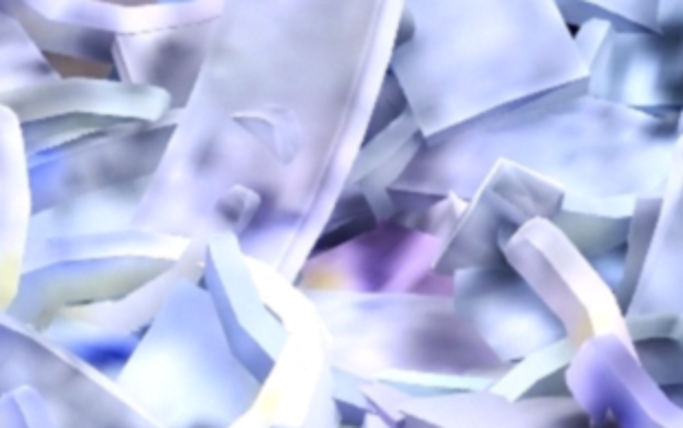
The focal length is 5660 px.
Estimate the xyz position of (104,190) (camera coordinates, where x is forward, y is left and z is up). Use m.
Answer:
(0.901, 0.038, 0.004)

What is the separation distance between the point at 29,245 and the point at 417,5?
7.7 cm

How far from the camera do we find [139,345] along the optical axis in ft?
2.863

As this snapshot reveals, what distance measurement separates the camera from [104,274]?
88.7cm

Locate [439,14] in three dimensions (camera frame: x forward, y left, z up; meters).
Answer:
(0.921, -0.016, 0.032)

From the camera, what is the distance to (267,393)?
858 mm

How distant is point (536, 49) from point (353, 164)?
0.036 meters

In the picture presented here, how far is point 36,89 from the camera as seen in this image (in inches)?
35.69

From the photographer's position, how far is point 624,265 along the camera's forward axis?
0.868 meters

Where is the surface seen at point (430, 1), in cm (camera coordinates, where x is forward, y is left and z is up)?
(92.3, -1.5, 3.5)

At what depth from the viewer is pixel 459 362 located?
0.865 m

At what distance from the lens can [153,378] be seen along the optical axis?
2.856 feet

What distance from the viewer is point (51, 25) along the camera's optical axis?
929 mm

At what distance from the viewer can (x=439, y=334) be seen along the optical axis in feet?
2.859
